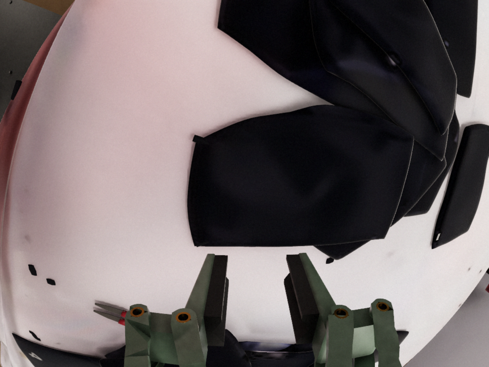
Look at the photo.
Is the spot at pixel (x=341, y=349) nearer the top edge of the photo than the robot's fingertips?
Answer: no
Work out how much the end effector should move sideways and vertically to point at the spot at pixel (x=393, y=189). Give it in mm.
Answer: right: 155, up: 16
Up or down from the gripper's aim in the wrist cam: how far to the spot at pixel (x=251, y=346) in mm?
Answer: down: 246
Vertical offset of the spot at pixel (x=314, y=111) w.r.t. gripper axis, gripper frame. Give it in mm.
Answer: up: 92
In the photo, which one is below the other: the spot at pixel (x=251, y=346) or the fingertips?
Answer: the spot at pixel (x=251, y=346)
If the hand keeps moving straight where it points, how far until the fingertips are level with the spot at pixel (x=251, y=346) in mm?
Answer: 126
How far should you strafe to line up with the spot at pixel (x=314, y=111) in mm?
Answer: right: 53
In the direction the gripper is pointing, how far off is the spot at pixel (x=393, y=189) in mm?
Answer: 106
